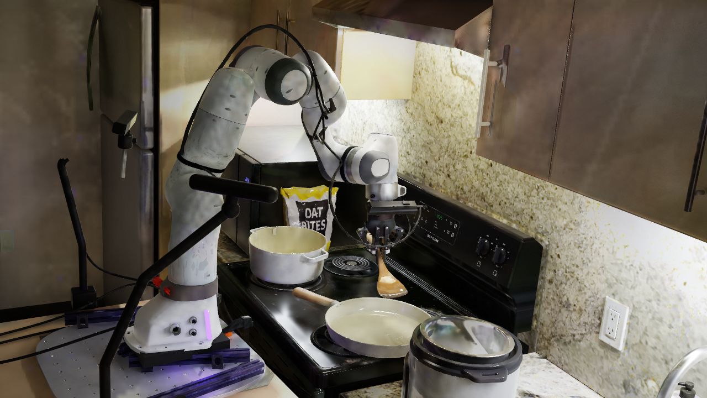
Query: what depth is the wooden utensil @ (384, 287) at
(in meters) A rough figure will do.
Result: The depth of the wooden utensil @ (384, 287) is 2.1 m.
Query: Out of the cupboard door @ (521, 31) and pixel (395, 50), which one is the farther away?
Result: From the camera's viewpoint, the farther of the cupboard door @ (521, 31) and pixel (395, 50) is pixel (395, 50).
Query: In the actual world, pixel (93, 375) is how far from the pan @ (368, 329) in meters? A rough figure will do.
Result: The distance separating pixel (93, 375) and the pan @ (368, 329) is roughly 0.7 m.
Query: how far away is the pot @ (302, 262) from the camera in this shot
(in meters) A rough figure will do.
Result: From the viewpoint of this photo, the pot @ (302, 262) is 2.3 m away.
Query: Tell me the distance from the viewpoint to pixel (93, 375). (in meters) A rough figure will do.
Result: In this image, the depth of pixel (93, 375) is roughly 1.7 m.
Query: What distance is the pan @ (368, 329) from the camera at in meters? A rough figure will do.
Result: The z-distance from the camera to the pan @ (368, 329) is 2.0 m.
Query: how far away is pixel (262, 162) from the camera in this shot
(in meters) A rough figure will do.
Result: The camera depth at pixel (262, 162) is 2.6 m.
